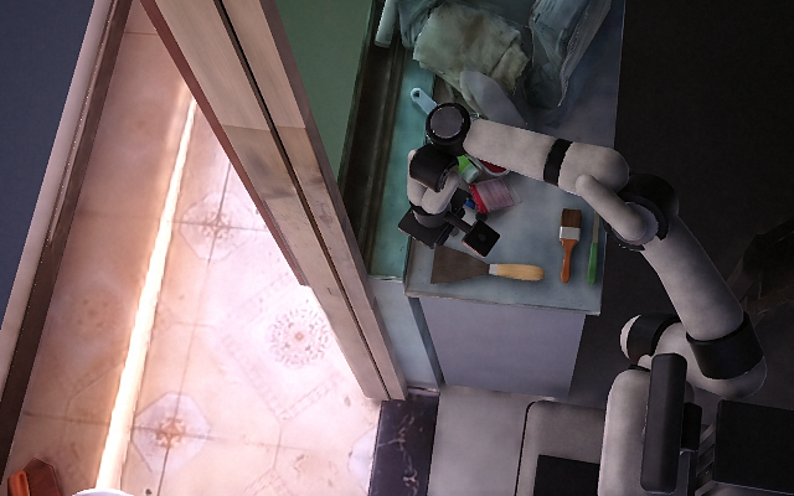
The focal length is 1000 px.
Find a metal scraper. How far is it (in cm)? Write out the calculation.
Position in the image: (458, 262)
Endpoints: (433, 264), (524, 264)
Size in the image = 524 − 433 = 91 px
True size ≈ 16.2 cm
Depth = focal length × true size / size in the image = 1000 × 16.2 / 91 = 178.0 cm
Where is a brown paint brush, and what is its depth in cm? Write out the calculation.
Position in the image: (571, 237)
Endpoints: (564, 282), (572, 209)
Size in the image = √((572 − 564)² + (282 − 209)²) = 73 px
True size ≈ 13.6 cm
Depth = focal length × true size / size in the image = 1000 × 13.6 / 73 = 186.3 cm
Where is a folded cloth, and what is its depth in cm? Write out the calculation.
Position in the image: (499, 48)
Endpoints: (423, 27), (522, 73)
Size in the image = √((522 − 423)² + (73 − 27)²) = 109 px
True size ≈ 20.5 cm
Depth = focal length × true size / size in the image = 1000 × 20.5 / 109 = 188.1 cm
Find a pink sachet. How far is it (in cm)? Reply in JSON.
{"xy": [481, 191], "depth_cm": 182.1}
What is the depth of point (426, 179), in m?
1.406
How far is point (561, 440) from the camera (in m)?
2.358
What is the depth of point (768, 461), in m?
1.305
